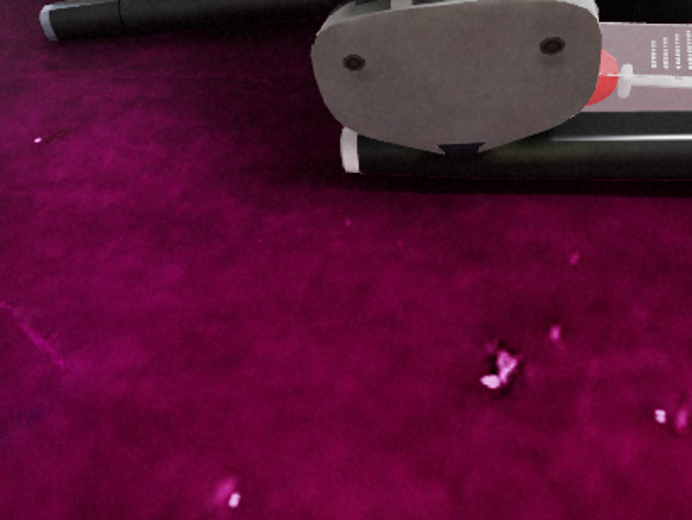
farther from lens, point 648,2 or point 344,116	point 648,2
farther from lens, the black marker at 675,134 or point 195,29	point 195,29
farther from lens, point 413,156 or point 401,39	point 413,156
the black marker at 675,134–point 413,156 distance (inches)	2.4
